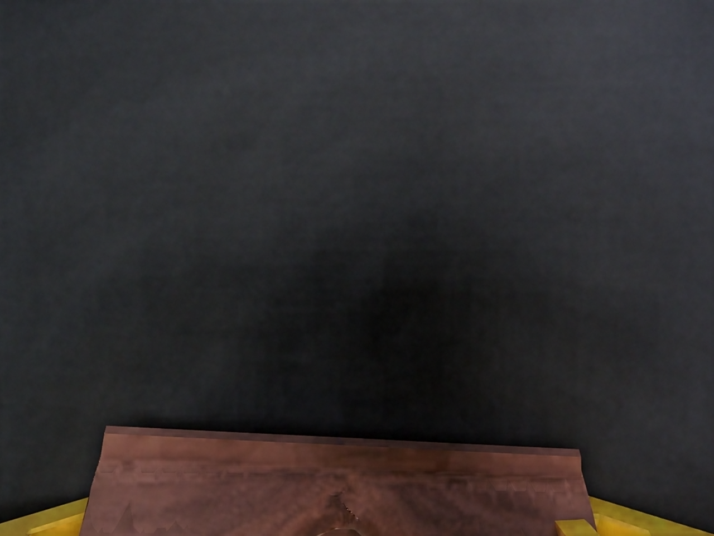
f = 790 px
Any idea how far the surface at (651,246) is from the surface at (391,43)? -> 36 mm
Can you tell how far the surface at (54,36) is from the camera? -> 85 mm
How far are the surface at (597,511) and the surface at (530,81) from each other? -> 47 mm
does the camera sit more than 50 mm from the surface at (498,383) -> yes
Is the surface at (391,43) less than 60 mm from the camera? -> no
distance camera the surface at (597,511) -> 84 mm
At what distance from the camera does the surface at (651,246) appear? -> 88 mm
distance from camera to the surface at (391,421)? -> 90 mm
